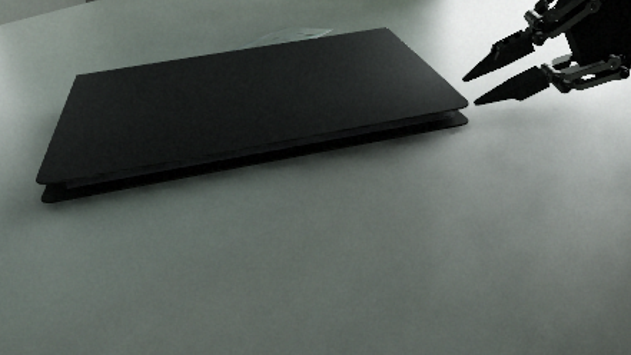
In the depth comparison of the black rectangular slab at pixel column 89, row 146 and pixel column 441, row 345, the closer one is pixel column 441, row 345.
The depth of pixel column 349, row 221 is 40.6 centimeters.
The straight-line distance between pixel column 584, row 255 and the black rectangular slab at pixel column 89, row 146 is 36.2 centimeters.
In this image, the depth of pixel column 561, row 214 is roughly 38.3 centimeters.
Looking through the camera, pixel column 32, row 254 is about 41.9 centimeters away.
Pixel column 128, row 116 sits 55.9 centimeters from the camera.
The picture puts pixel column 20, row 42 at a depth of 98.3 centimeters.
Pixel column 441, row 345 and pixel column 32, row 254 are 25.9 centimeters apart.
